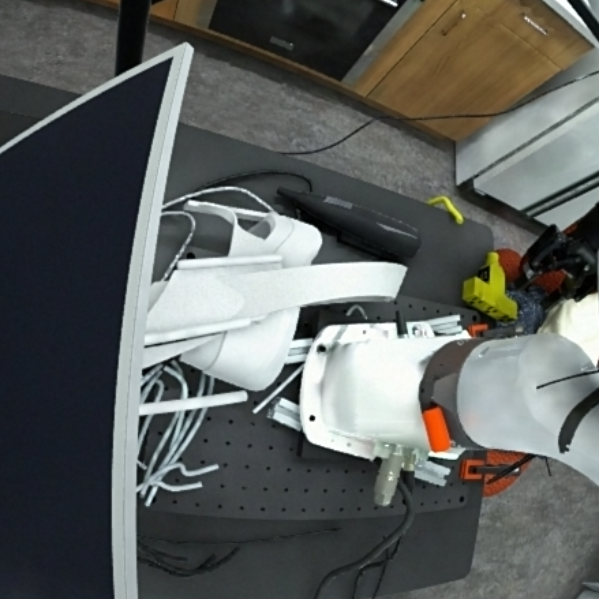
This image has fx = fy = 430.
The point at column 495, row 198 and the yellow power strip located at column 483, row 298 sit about 1254mm from each other.
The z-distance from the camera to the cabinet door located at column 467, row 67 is 1210mm.
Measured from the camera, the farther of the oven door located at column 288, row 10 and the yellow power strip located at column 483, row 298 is the oven door.
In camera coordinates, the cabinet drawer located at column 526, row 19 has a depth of 923mm.
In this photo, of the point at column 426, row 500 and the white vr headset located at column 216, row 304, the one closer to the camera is the white vr headset located at column 216, row 304.
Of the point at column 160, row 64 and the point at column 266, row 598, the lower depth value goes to the point at column 160, row 64.
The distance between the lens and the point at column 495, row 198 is 1657mm.
